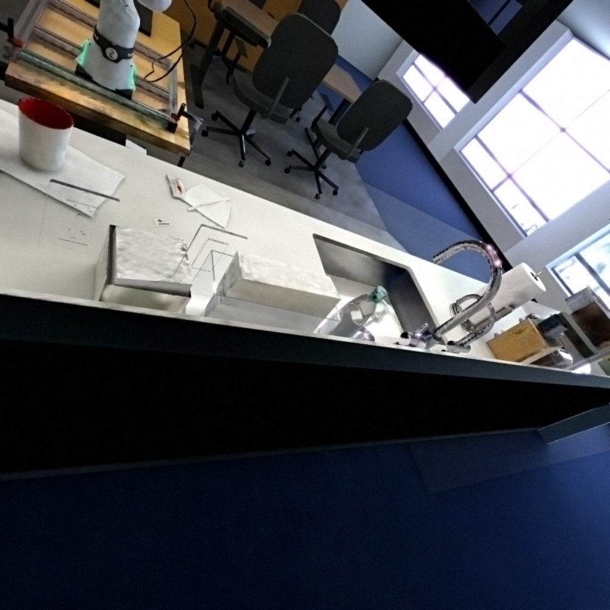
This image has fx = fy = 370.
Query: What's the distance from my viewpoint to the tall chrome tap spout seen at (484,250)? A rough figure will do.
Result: ~103 centimetres
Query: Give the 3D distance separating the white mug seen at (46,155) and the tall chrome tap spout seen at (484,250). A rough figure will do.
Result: ~108 centimetres
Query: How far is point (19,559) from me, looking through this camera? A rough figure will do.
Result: ~104 centimetres
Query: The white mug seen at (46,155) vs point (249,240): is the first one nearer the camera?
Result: yes
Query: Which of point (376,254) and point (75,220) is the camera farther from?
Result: point (376,254)
